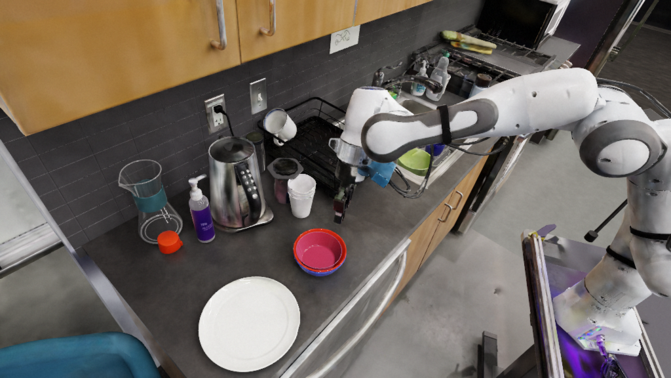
the long curved bar at <320, 358> depth (metres): 0.94
the white plate at <248, 315> to the faucet at <377, 82> dist (metres): 1.04
camera depth of the small orange cap at <166, 243> (metres): 0.90
closest to lens, the purple pump bottle at <206, 232> or the spot at <442, 281>: purple pump bottle at <206, 232>
the faucet at <377, 82> camera range (metres): 1.45
nearest to cam (the white plate at <248, 315>|the pink bowl at <320, 245>): white plate
